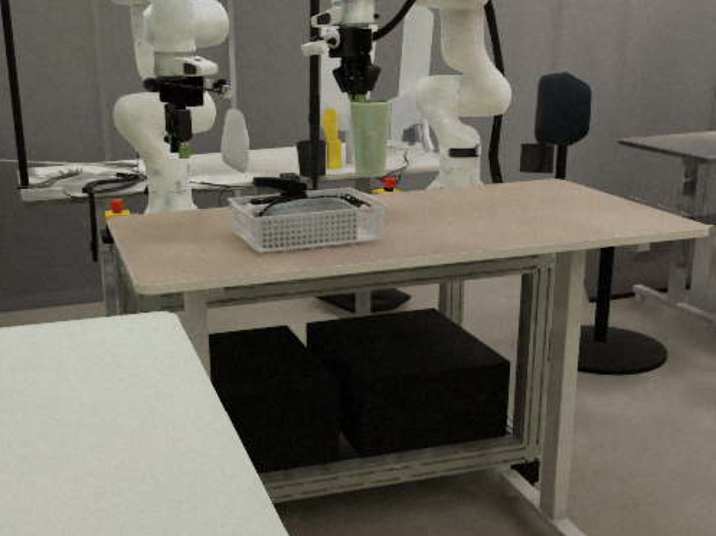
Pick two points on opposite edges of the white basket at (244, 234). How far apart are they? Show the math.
True size ≈ 32.0 cm
Edge pixels: (233, 226), (384, 213)
Size in the image = √((384 − 233)² + (226 − 213)²) = 152 px
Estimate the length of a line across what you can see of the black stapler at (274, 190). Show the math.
True size ≈ 10.9 cm
Edge pixels: (254, 190), (305, 190)
Size in the image = 305 − 254 = 51 px
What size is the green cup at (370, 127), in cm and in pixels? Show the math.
True size ≈ 17.4 cm
Edge pixels: (370, 99), (370, 176)
Size in the image = 176 − 99 = 77 px
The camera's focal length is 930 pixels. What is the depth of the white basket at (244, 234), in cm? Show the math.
Distance = focal length × true size ÷ size in the image = 930 × 32.0 ÷ 152 = 195.8 cm
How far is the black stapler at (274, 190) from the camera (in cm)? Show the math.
Distance = focal length × true size ÷ size in the image = 930 × 10.9 ÷ 51 = 198.8 cm
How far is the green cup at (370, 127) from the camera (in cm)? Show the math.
Distance = focal length × true size ÷ size in the image = 930 × 17.4 ÷ 77 = 210.2 cm
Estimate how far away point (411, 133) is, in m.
3.14
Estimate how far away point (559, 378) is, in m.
2.30
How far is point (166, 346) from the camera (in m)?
1.40
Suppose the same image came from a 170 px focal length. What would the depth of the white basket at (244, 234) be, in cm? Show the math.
Distance = focal length × true size ÷ size in the image = 170 × 32.0 ÷ 152 = 35.8 cm
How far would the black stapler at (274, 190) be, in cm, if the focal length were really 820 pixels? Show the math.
Distance = focal length × true size ÷ size in the image = 820 × 10.9 ÷ 51 = 175.3 cm
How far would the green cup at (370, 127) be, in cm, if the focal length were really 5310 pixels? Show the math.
Distance = focal length × true size ÷ size in the image = 5310 × 17.4 ÷ 77 = 1199.9 cm
